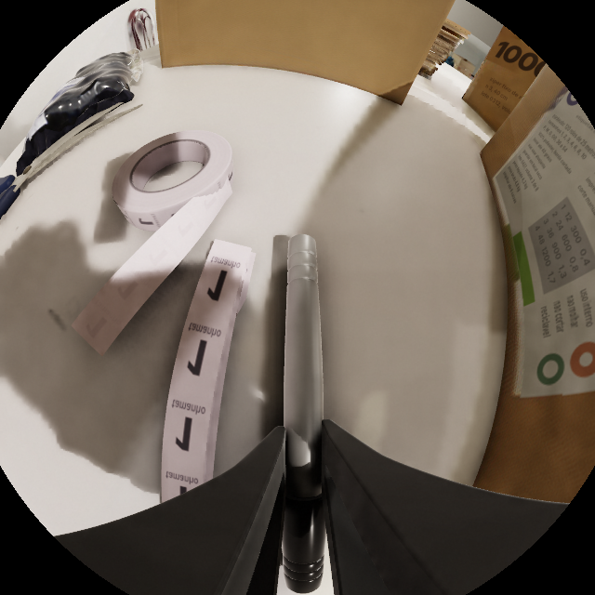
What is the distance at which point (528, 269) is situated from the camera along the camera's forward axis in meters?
0.094

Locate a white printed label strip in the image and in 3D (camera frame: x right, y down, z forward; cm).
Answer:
[192, 383], at (-3.4, 2.8, 6.7)

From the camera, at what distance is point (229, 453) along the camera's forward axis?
66 mm

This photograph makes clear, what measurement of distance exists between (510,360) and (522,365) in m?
0.010

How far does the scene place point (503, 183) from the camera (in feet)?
0.437

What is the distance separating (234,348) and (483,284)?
13.7 centimetres

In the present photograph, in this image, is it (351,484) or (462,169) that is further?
(462,169)

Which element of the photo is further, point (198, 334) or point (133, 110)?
point (133, 110)

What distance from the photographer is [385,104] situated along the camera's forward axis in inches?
6.94

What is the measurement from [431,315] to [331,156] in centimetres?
10.5

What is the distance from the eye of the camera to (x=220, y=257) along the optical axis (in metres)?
0.084

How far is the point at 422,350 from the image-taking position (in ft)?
0.290

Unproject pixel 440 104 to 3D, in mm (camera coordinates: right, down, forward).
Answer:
(226, -306, 234)

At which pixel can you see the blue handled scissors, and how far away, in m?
(100, 125), 0.113 m

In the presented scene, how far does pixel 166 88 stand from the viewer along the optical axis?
5.78 inches

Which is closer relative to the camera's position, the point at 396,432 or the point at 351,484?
the point at 351,484

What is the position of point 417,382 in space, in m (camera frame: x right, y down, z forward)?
(0.049, 0.035, 0.083)

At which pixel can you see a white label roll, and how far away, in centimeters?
[128,290], 6.3 centimeters

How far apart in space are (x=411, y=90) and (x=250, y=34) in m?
0.244

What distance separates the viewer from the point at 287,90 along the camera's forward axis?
156 millimetres
